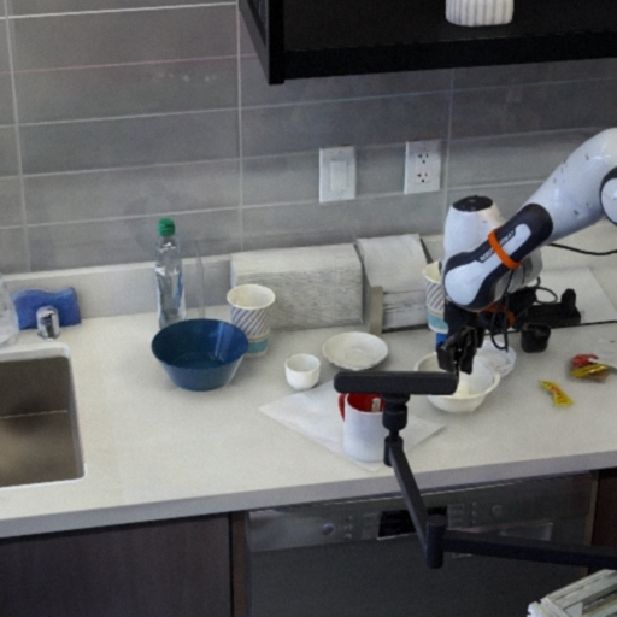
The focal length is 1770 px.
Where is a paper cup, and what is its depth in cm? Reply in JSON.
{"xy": [250, 301], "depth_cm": 330.6}
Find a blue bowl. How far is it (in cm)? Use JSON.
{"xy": [189, 352], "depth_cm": 328.4}
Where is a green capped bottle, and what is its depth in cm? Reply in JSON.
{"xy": [171, 288], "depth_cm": 330.2}
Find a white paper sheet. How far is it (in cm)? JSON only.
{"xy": [304, 415], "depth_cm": 313.5}
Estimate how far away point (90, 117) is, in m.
3.208
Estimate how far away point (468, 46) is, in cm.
291.1
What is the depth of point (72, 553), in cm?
296.6
